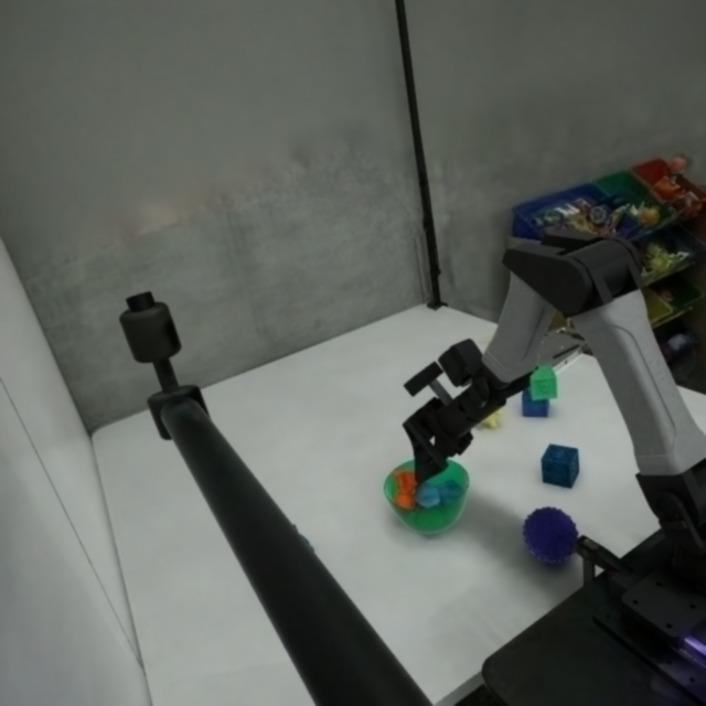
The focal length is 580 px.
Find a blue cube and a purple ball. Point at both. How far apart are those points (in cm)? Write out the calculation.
Blue cube: at (533, 406), depth ≈ 128.8 cm
Purple ball: at (551, 532), depth ≈ 88.3 cm
Gap across the image ≈ 18.4 cm
Depth gap = 128.8 − 88.3 = 40.5 cm
Straight-line distance = √(gap across the image² + depth gap²) = √(18.4² + 40.5²) = 44.5 cm
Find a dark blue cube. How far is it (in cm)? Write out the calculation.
Location: (565, 463)
Edge pixels: (556, 485), (563, 445)
Span in the image = √((563 − 556)² + (485 − 445)²) = 41 px
True span ≈ 7.5 cm
Distance from the camera = focal length × true span ÷ span in the image = 580 × 7.5 ÷ 41 = 106.1 cm
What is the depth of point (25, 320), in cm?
119.8
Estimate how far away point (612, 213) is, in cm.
206.9
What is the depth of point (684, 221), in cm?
238.8
